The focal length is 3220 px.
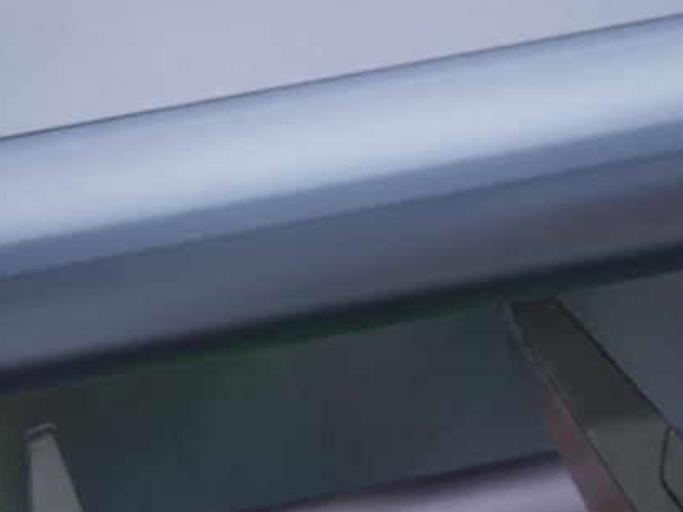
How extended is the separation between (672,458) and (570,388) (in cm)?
1.7

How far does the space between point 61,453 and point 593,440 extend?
7.3cm

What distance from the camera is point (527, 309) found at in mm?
447

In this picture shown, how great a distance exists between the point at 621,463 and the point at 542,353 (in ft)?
0.06

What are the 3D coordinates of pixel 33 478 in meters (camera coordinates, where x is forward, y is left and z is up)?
(0.440, 0.042, -0.030)

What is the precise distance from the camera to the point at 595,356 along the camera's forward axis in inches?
17.44

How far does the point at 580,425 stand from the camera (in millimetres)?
439

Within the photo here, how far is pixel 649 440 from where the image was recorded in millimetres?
437

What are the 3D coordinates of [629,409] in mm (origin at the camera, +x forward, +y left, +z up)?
(439, -39, -21)

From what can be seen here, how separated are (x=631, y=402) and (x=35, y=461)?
0.08 m

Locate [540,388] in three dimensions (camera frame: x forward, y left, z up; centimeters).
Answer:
(45.1, -2.8, -1.8)

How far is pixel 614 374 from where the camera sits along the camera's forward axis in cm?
44.2

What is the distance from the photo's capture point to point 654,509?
0.43 metres

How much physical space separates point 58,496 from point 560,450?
2.89 inches

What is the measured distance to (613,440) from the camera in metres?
0.44

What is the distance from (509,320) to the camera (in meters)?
0.45

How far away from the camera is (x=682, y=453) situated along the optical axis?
0.44m
